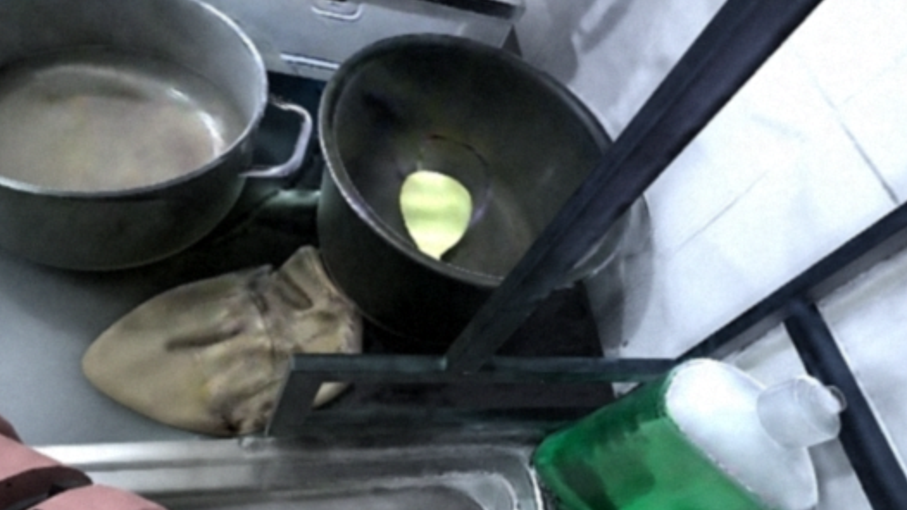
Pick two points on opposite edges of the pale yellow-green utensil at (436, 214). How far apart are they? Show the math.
Actual span ≈ 6.8 cm
Endpoints: (400, 196), (465, 229)
Span in pixels = √((465 − 400)² + (229 − 196)²) = 73 px
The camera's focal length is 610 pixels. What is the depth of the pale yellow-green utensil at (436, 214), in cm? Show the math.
Distance = focal length × actual span ÷ span in pixels = 610 × 6.8 ÷ 73 = 56.8 cm
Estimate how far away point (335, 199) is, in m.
0.424
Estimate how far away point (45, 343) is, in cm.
40.6
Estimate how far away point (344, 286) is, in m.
0.468
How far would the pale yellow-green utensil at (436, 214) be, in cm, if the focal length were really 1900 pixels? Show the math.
Distance = focal length × actual span ÷ span in pixels = 1900 × 6.8 ÷ 73 = 177.0 cm
